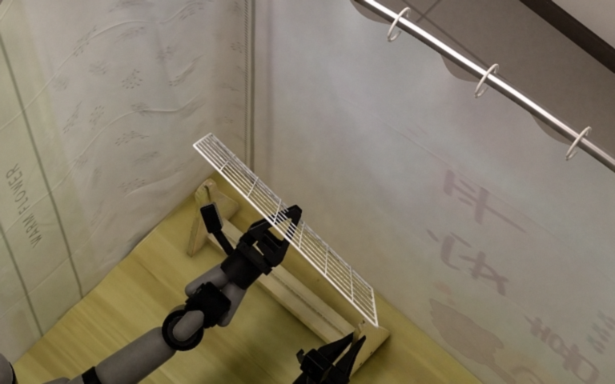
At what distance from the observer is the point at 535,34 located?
155.05 inches

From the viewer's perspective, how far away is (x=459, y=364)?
9.358 ft

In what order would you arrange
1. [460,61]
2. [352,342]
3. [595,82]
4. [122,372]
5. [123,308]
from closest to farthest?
[460,61]
[122,372]
[352,342]
[123,308]
[595,82]

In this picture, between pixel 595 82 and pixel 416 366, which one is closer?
pixel 416 366

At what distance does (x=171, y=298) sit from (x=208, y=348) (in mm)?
115

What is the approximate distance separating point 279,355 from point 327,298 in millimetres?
133

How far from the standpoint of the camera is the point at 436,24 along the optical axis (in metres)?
3.956

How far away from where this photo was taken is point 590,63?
390.5 cm

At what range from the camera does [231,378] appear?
112.28 inches

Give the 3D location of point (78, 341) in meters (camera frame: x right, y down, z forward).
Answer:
(-0.400, 0.260, 2.885)

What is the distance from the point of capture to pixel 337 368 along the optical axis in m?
2.664

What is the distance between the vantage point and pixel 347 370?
8.898ft

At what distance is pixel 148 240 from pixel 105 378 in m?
0.474

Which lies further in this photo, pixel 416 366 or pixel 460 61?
pixel 416 366

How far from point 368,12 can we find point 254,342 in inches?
51.90

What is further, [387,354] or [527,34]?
[527,34]

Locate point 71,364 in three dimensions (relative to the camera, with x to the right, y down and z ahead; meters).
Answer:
(-0.408, 0.299, 2.869)

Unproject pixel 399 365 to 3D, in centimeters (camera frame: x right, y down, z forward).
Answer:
(15.8, 29.9, 285.4)

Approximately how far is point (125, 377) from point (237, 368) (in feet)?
1.208

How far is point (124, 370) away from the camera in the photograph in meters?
2.525

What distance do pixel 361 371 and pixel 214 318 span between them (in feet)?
1.468

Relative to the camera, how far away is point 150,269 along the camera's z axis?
293.5 cm

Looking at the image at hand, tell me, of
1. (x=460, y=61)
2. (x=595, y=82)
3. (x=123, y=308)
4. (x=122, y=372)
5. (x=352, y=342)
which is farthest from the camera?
(x=595, y=82)
